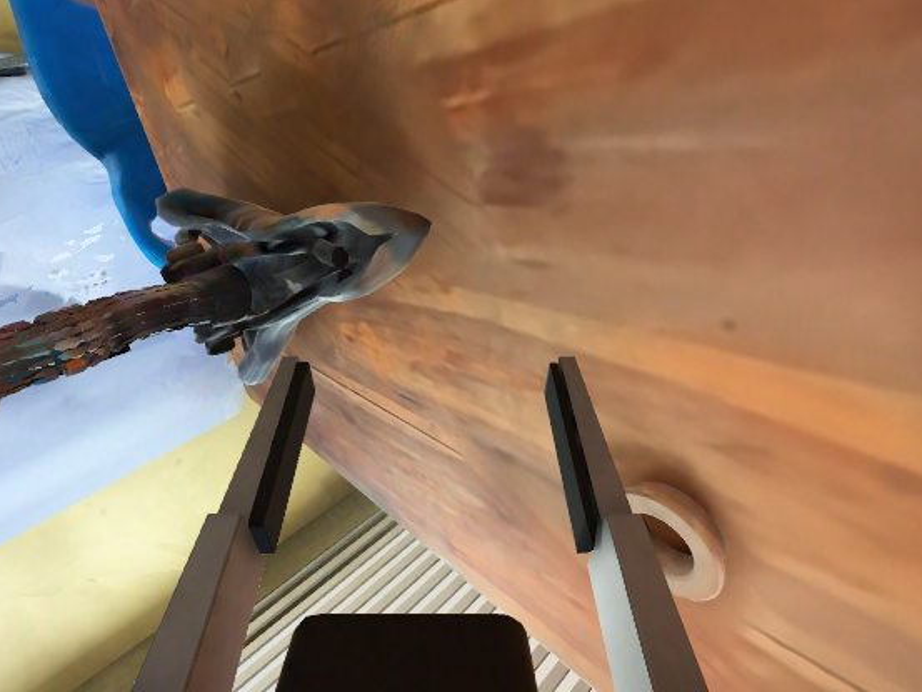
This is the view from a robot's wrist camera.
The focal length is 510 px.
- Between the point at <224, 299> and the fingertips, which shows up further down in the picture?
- The fingertips are further down in the picture.
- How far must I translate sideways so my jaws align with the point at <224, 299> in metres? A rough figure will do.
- Close to 0.11 metres left.
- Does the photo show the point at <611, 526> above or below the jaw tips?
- The point at <611, 526> appears below the jaw tips in the photo.
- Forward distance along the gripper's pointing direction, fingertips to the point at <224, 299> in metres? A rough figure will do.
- Around 0.11 metres to go.
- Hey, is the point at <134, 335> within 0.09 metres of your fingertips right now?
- No
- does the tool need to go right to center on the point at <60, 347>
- No
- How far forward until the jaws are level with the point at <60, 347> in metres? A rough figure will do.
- Approx. 0.04 metres.
